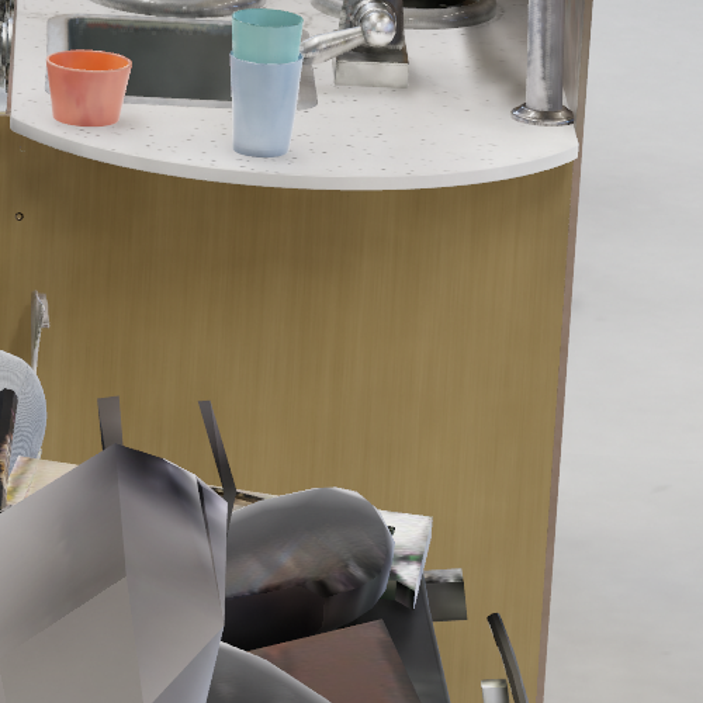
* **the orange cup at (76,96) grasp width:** 0.05 m.
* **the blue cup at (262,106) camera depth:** 4.51 m.
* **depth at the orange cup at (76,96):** 4.56 m.
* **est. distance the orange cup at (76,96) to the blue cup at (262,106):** 0.14 m.
